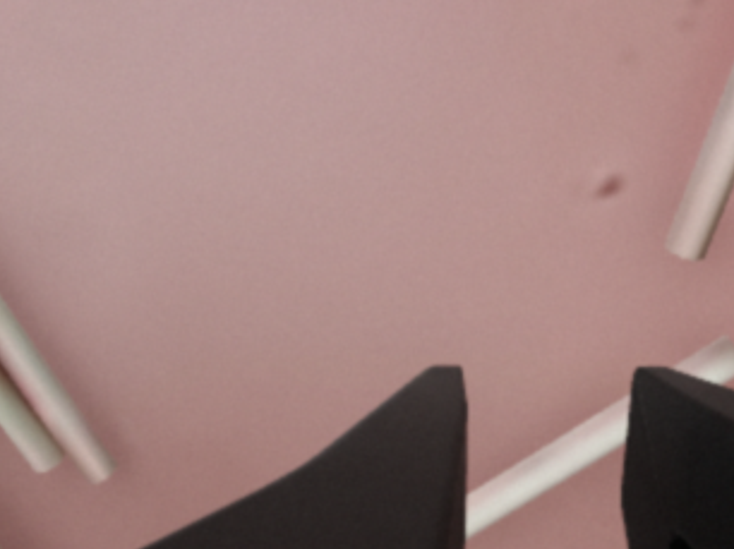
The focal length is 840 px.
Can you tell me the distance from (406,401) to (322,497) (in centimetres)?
2.0

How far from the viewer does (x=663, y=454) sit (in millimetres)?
59

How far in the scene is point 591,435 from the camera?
0.123 m

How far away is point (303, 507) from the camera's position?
32 millimetres

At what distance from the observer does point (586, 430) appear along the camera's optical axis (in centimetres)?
12.4

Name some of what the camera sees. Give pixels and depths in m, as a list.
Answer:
- loose white stick (574, 456): 0.124 m

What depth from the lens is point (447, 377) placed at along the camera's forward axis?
0.203 feet

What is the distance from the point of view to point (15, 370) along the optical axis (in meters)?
0.123

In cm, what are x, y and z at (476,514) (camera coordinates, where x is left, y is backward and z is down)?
(-1.7, -12.9, 3.7)

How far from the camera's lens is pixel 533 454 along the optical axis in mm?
129

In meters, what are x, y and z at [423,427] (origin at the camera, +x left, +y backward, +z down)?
(-0.003, -0.045, 0.008)

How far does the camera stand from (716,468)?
0.048 metres
